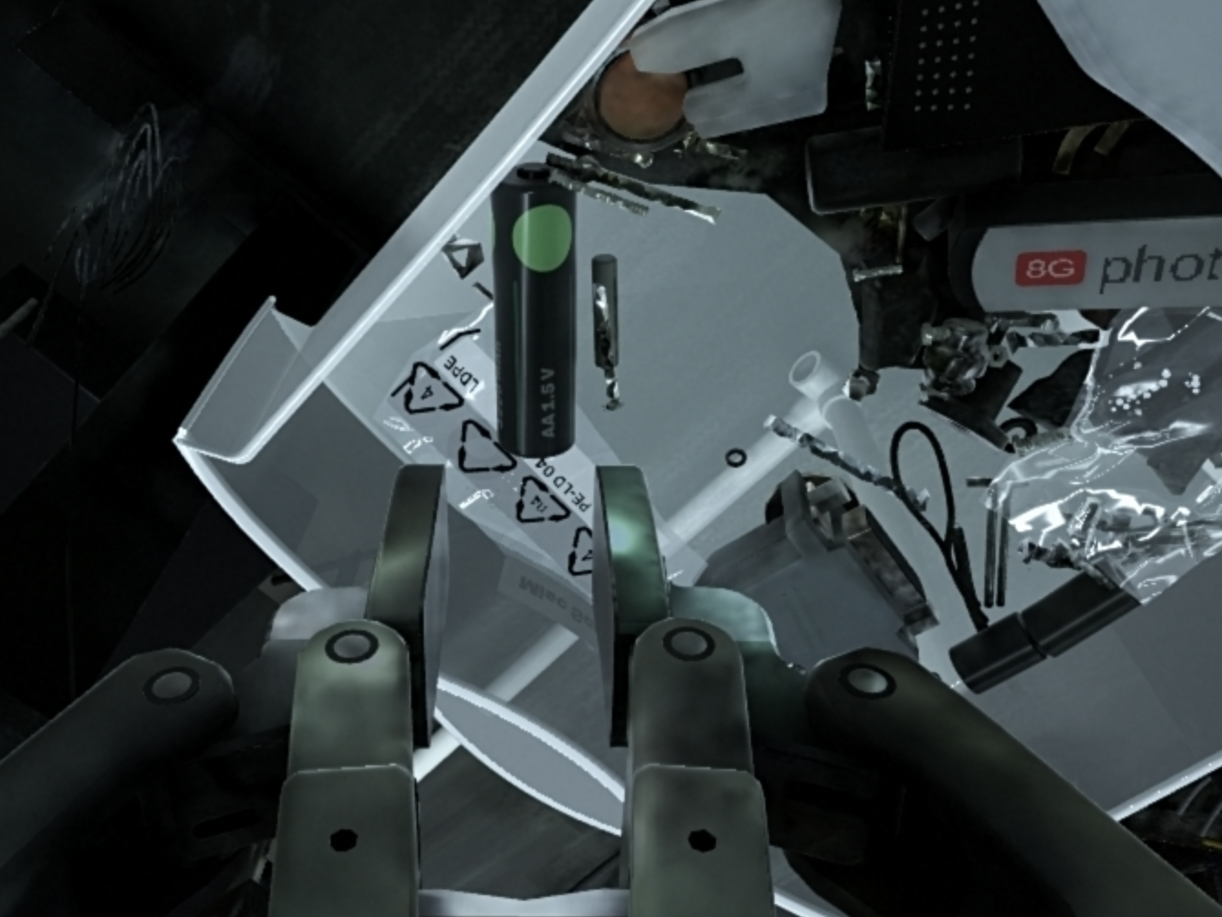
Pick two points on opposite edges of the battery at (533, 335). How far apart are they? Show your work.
Physical size ≈ 5.1 cm
Endpoints: (533, 163), (533, 458)
Size in pixels = 458 - 163 = 295 px
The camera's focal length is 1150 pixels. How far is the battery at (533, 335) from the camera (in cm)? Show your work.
Depth = focal length · physical size / size in pixels = 1150 · 5.1 / 295 = 19.9 cm
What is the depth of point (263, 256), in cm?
97.6
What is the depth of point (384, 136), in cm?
110.9
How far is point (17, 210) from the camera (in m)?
1.185
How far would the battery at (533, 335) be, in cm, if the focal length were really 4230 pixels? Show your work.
Depth = focal length · physical size / size in pixels = 4230 · 5.1 / 295 = 73.1 cm
